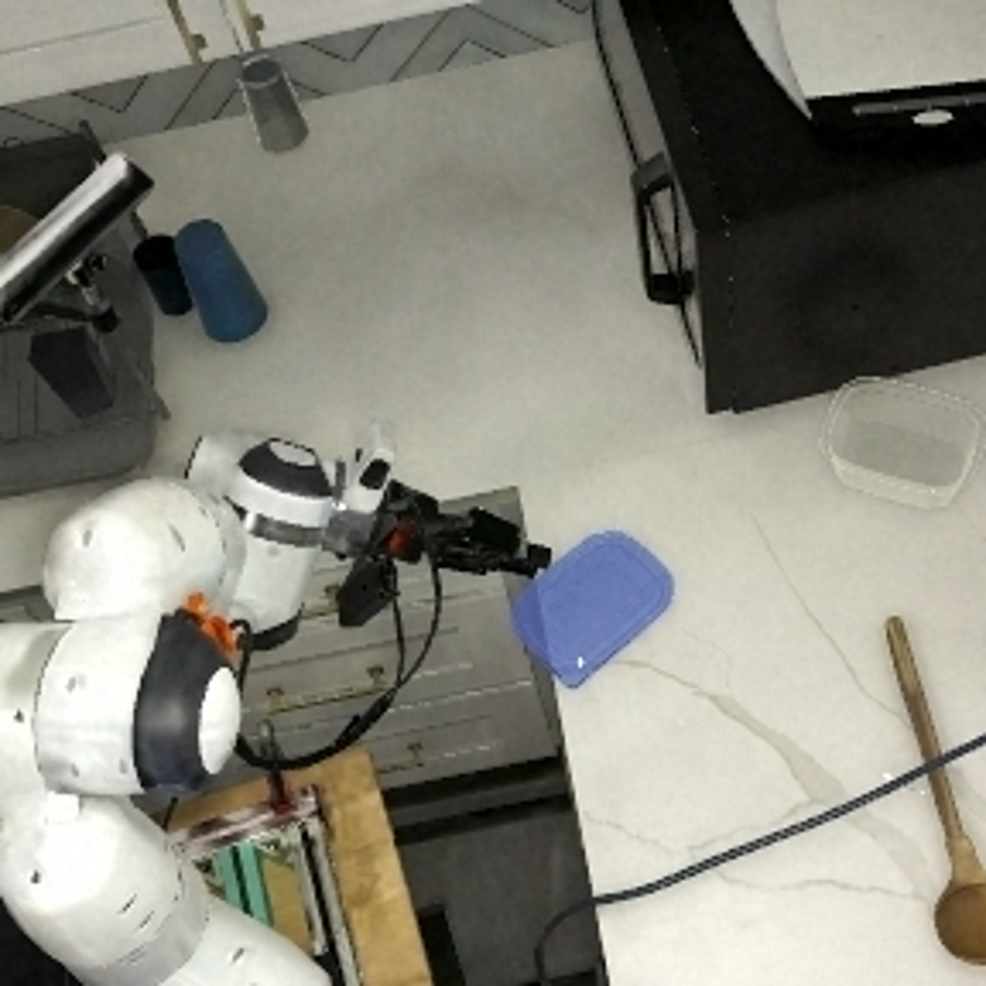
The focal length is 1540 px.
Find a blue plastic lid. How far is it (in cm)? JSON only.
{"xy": [563, 611], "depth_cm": 155.3}
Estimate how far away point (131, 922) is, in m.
1.022
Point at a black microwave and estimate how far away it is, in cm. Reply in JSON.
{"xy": [946, 213], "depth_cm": 141.2}
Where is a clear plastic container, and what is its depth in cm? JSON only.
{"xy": [891, 422], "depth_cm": 160.8}
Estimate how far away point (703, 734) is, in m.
1.474
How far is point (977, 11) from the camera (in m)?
1.427
